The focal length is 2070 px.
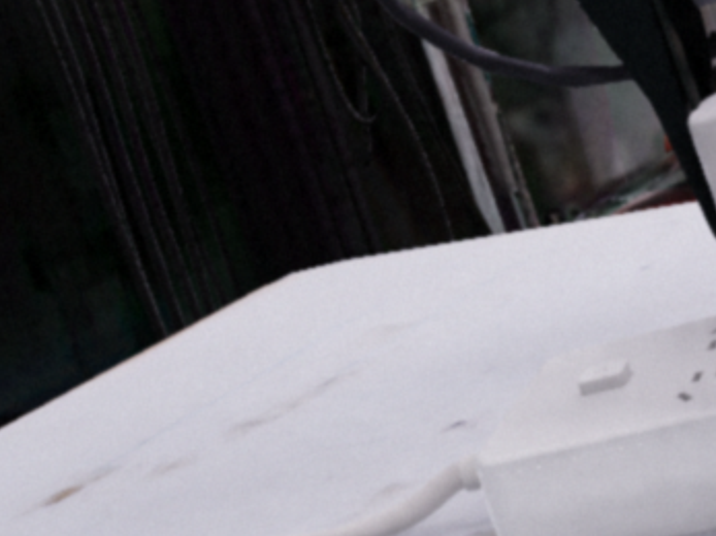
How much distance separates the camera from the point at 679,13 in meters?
0.517

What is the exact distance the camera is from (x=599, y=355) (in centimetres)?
56.0

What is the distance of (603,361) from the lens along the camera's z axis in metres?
0.552

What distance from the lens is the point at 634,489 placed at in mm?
489

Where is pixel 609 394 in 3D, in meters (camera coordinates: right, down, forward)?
(0.063, 0.032, 0.520)

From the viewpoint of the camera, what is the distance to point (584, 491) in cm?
49.3

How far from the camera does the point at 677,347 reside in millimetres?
541

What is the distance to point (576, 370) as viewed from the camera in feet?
1.816

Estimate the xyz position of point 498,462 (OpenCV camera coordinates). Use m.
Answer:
(0.034, 0.047, 0.499)

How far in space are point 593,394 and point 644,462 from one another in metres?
0.042

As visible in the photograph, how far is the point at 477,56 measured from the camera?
0.616m

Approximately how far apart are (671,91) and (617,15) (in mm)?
22

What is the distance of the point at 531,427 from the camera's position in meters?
0.515

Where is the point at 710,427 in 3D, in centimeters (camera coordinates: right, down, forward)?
(8.2, 3.7, 47.9)
